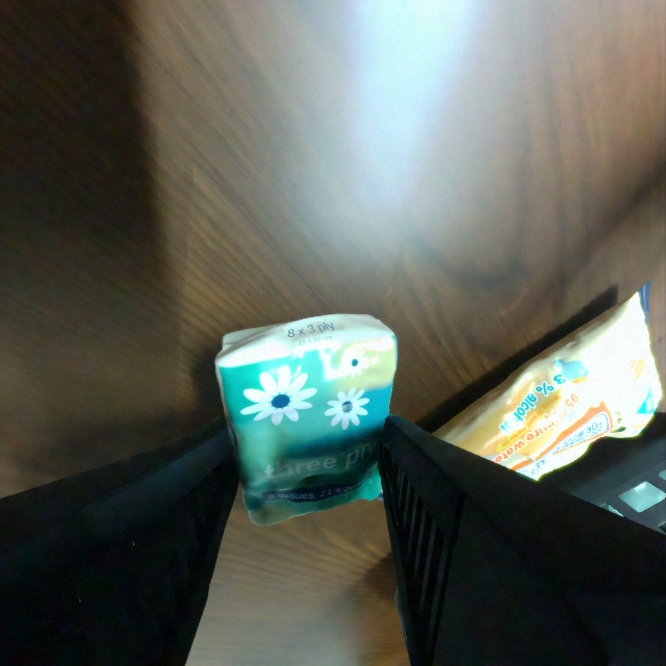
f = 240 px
The teal green pack at [275, 380] lies at a distance from point [466, 587] of about 4.8 centimetres.
Relative to the camera, the teal green pack at [275, 380] sits at a depth of 6.0 centimetres.
The depth of point [235, 323] is 11.3 centimetres.
Point [414, 325] has a depth from the camera of 13.7 centimetres.
